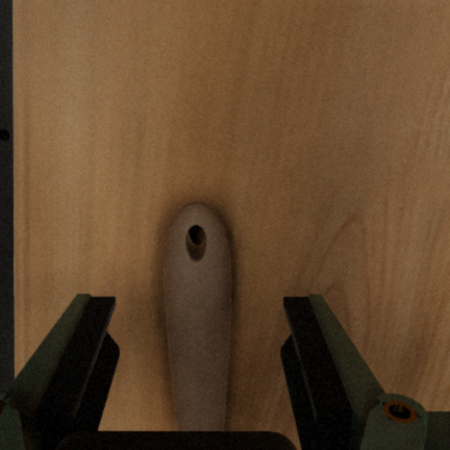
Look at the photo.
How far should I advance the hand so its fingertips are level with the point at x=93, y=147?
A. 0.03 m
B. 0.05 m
A
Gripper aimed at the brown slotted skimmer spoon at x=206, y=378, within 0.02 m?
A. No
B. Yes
A
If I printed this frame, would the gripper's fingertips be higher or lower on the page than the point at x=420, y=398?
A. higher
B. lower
A
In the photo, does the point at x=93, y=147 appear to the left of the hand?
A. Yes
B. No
A
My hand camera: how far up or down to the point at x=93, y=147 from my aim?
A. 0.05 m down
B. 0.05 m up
B
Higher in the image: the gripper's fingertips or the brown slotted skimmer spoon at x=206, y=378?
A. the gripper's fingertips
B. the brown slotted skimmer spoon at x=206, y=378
A
